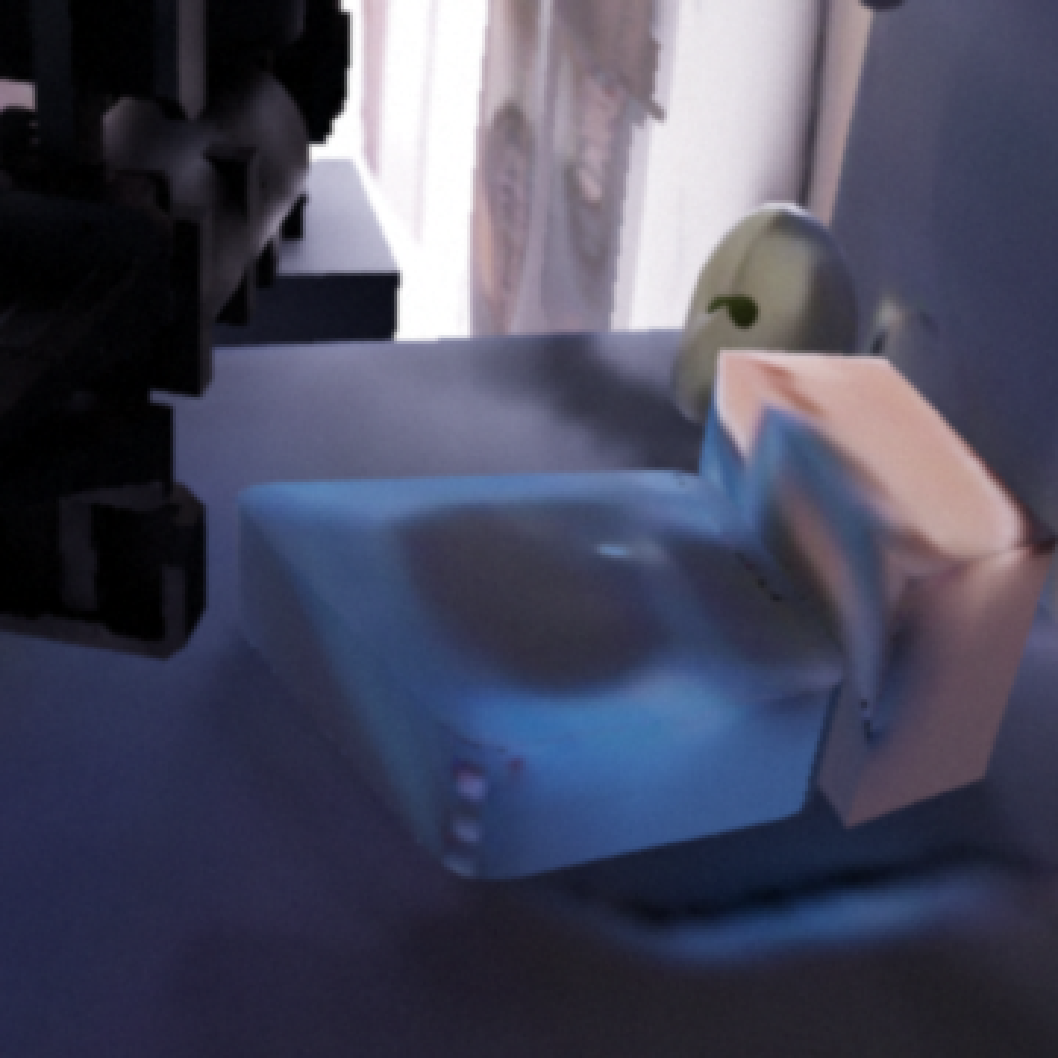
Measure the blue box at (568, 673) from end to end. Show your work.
Real size ≈ 17.9 cm
Edge pixels: (285, 683), (843, 665)
Apparent size = √((843 - 285)² + (683 - 665)²) = 558 px
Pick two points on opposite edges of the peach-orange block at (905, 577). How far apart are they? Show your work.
Real size ≈ 15.1 cm
Edge pixels: (821, 356), (982, 778)
Apparent size = √((982 - 821)² + (778 - 356)²) = 452 px
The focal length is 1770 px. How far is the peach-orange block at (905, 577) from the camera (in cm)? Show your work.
Distance = focal length × real size / apparent size = 1770 × 15.1 / 452 = 59.1 cm
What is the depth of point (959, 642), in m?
0.532
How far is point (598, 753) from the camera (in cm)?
51.0
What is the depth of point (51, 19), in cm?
38.7
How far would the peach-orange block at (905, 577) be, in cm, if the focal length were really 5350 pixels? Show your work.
Distance = focal length × real size / apparent size = 5350 × 15.1 / 452 = 178.7 cm
